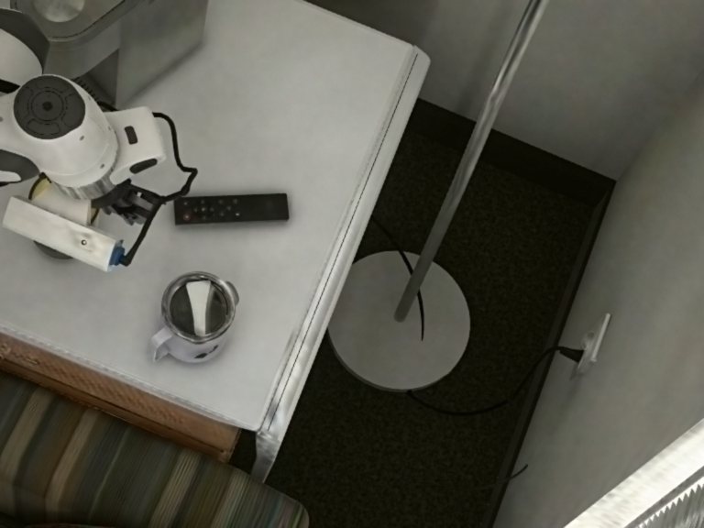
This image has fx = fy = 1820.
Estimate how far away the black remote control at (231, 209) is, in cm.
243.2
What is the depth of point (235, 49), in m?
2.513
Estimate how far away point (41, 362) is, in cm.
236.5
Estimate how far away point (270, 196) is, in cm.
243.1
